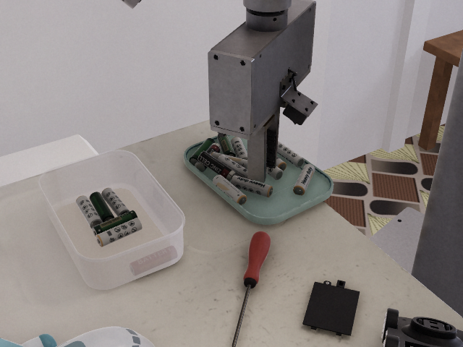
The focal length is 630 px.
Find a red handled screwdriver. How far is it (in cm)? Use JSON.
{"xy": [254, 263], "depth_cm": 62.2}
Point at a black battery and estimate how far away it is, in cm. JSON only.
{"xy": [206, 161], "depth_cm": 75.1}
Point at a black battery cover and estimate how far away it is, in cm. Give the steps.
Position in the image: (337, 319)
Opposite edges: (309, 300), (355, 311)
Size in pixels = √((355 − 309)² + (311 − 300)²) = 47 px
Actual size ≈ 4.4 cm
Distance from the camera = focal length × actual size / size in pixels = 630 × 4.4 / 47 = 59.0 cm
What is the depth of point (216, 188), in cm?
73.3
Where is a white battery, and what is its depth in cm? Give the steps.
Position in the image: (249, 186)
Opposite edges: (231, 180), (272, 192)
Size in pixels = √((272 − 231)² + (192 − 180)²) = 43 px
Actual size ≈ 5.1 cm
Distance from the camera = focal length × actual size / size in pixels = 630 × 5.1 / 43 = 74.7 cm
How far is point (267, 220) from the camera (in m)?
0.69
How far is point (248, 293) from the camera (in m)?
0.60
